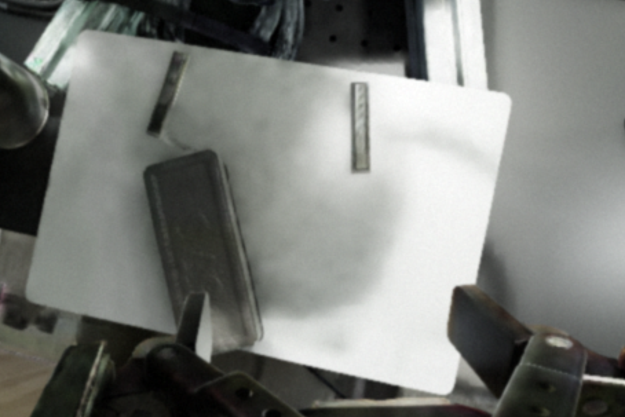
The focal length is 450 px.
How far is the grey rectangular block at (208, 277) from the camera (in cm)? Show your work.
Actual size ≈ 12.5 cm
Endpoints: (181, 157), (225, 352)
Size in the image = sqrt((225 - 181)^2 + (352 - 157)^2) = 200 px
Distance from the camera = focal length * actual size / size in the image = 450 * 12.5 / 200 = 28.1 cm
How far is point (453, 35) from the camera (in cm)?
31.5
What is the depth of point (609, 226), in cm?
33.7
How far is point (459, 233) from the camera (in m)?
0.290
